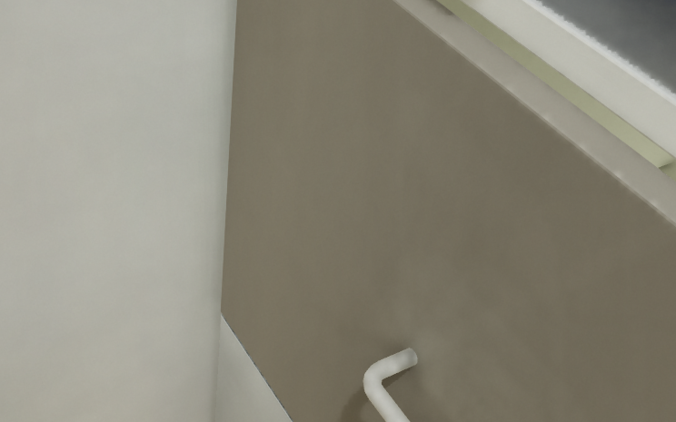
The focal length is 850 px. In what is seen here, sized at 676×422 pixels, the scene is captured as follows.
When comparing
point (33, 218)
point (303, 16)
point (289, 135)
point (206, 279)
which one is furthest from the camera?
point (206, 279)

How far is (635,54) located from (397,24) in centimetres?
9.1

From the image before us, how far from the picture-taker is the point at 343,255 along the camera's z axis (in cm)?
41.1

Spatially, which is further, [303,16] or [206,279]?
[206,279]

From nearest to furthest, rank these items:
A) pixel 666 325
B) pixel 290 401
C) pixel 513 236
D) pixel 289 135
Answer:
pixel 666 325, pixel 513 236, pixel 289 135, pixel 290 401

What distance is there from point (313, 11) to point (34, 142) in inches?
6.82

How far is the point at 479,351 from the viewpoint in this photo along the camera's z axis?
13.26 inches

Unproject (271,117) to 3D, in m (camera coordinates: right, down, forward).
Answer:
(-0.034, -0.048, 0.437)

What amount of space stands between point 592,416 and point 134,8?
0.290 meters

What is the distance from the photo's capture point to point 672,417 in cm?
26.0

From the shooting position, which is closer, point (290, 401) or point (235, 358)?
point (290, 401)

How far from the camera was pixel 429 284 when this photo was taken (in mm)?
354

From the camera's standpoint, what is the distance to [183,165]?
51.1 centimetres

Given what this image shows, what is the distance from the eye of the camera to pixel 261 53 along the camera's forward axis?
427mm

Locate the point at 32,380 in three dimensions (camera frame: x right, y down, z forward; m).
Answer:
(-0.203, 0.113, 0.559)

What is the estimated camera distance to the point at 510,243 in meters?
0.303

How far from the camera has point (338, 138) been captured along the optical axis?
1.264ft

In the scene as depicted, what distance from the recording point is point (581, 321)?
0.283m

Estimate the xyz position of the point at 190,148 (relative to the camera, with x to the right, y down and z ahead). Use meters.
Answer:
(-0.088, -0.037, 0.505)

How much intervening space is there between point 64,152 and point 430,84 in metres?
0.231

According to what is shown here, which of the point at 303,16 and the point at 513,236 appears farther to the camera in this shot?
the point at 303,16

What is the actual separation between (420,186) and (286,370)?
0.212m

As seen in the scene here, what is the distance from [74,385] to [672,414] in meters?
0.435
